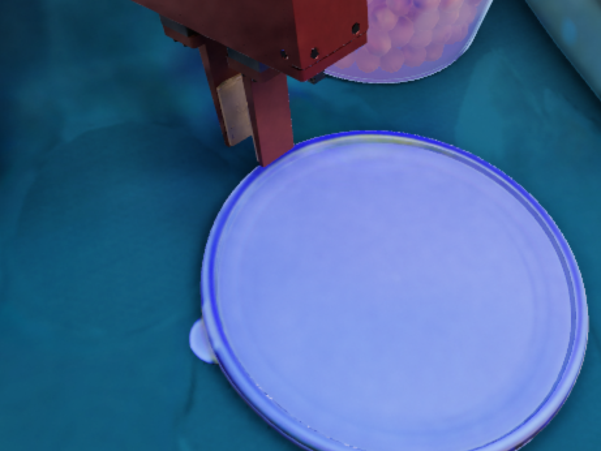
- What's the distance from my viewpoint to the purple lid @ (330, 260) (mm)?
- Relative to the camera, the purple lid @ (330, 260) sits at a depth of 392 millimetres.
- The surface at (511, 12) or the surface at (300, 374), farther from camera?
- Of the surface at (511, 12) and the surface at (300, 374), the one farther from the camera is the surface at (511, 12).
- Next, the distance between the surface at (383, 185) and the purple lid @ (330, 260). In mm, please.
- The segment joining the surface at (383, 185) and the purple lid @ (330, 260) has a length of 63 millimetres.
- From this vantage point, how far off is the surface at (383, 185) (mm)?
- The distance between the lens and the surface at (383, 185) is 424 millimetres.
- Please report the distance between the lens and the surface at (213, 376). In mm, please.
- The estimated depth of the surface at (213, 376) from the camera is 354 millimetres.
- Based on this photo, what's the distance between the surface at (300, 374) and the surface at (511, 12) (mm)?
- The real-world distance between the surface at (300, 374) and the surface at (511, 12) is approximately 334 millimetres.
- How far off is the surface at (565, 80) from whoever took this picture (mm)?
- Seen from the camera, the surface at (565, 80) lies at a depth of 495 millimetres.
